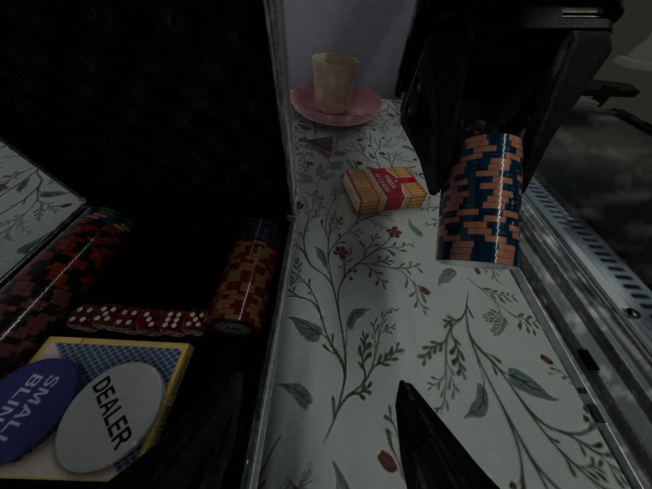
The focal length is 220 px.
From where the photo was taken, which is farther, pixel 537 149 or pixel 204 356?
pixel 204 356

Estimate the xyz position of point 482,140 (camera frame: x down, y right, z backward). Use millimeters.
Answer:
(-55, 83, -117)

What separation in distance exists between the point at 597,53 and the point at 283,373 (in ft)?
0.842

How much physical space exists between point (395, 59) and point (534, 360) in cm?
66.7

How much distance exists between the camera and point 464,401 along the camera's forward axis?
16.0 cm

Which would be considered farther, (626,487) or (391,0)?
(391,0)

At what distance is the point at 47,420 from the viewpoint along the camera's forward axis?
0.115m

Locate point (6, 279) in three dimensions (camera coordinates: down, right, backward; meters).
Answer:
(0.026, -0.232, -0.160)

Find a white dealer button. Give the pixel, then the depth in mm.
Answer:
(126, 395), 124 mm

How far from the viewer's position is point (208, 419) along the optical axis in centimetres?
6.3

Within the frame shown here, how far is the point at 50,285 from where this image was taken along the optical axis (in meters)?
0.153

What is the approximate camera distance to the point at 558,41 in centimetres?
11.5

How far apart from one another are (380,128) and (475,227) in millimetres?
407

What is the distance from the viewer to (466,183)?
0.388 ft

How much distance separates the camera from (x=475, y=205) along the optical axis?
11.4 cm

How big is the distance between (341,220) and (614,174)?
19.66 inches

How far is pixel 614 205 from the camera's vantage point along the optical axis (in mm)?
321

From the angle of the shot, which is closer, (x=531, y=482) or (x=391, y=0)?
(x=531, y=482)

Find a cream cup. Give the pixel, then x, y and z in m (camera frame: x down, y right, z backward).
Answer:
(337, 70), at (-0.316, 0.020, -0.400)
